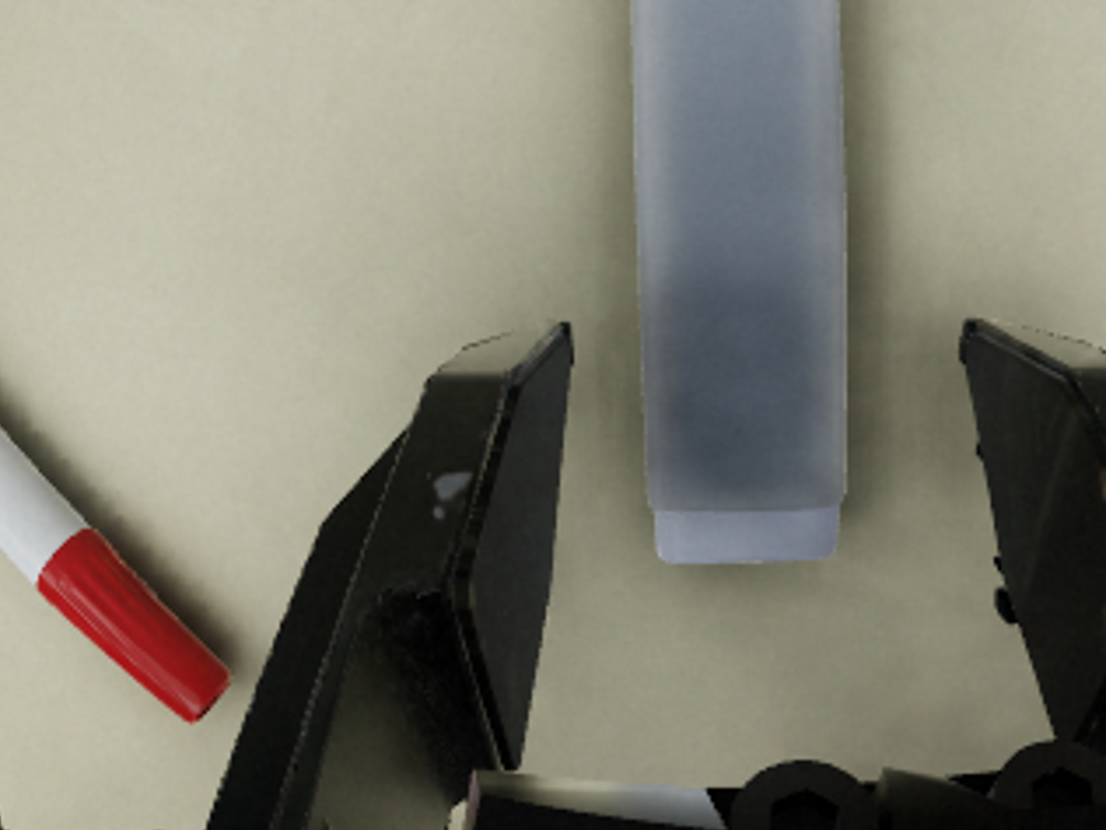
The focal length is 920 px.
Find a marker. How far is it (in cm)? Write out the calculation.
Position in the image: (778, 274)
Edge pixels: (637, 246), (846, 241)
Size in the image = sqrt((846 - 637)^2 + (246 - 241)^2) = 209 px
Physical size ≈ 2.6 cm
Distance from the camera = focal length * physical size / size in the image = 920 * 2.6 / 209 = 11.4 cm
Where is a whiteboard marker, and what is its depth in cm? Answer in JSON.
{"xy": [12, 495], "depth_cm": 12.1}
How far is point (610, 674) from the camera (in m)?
0.135
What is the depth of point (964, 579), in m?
0.133
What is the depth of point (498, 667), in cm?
6.9
